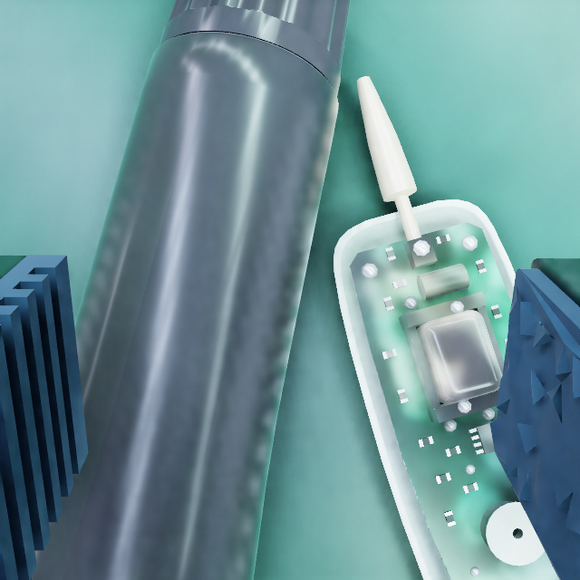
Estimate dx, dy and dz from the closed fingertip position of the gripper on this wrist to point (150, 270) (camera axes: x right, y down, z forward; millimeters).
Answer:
(-20, -11, 27)

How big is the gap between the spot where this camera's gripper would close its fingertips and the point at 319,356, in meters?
0.06

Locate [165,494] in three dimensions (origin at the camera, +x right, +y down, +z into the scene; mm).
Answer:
(-17, 28, 95)

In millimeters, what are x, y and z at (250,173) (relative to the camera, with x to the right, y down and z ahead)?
(-6, -18, 107)

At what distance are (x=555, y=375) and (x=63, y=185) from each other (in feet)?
0.36

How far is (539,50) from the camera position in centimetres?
14.9

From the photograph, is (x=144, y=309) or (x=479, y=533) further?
(x=479, y=533)

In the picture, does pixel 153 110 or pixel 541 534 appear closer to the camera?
pixel 541 534

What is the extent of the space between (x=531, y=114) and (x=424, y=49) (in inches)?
1.05

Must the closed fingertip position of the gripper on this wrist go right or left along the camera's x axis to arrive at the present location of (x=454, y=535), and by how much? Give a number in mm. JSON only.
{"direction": "right", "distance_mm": 30}

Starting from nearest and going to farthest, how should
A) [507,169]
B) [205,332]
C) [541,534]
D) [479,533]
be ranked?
1. [541,534]
2. [205,332]
3. [479,533]
4. [507,169]

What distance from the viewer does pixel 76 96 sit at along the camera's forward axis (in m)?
0.14

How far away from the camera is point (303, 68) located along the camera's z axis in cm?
11.4

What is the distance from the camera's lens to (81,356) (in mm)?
104

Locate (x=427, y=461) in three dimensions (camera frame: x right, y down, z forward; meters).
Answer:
(0.025, 0.031, 0.126)

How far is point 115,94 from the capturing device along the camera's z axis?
14.5 cm

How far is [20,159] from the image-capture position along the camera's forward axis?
143 mm

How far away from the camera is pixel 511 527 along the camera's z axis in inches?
4.67

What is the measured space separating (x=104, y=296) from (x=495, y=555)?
8.2cm

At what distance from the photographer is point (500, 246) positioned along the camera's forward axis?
0.13 meters

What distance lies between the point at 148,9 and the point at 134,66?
1.3 cm

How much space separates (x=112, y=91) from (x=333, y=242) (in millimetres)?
56

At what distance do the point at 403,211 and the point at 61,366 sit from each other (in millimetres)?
78

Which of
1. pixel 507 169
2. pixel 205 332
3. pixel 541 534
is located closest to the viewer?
pixel 541 534

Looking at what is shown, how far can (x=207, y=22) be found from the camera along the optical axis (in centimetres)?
11.3

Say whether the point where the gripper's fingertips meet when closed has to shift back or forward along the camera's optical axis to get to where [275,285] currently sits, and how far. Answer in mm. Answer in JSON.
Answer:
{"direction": "forward", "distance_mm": 33}

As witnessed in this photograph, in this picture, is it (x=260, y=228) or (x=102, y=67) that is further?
(x=102, y=67)
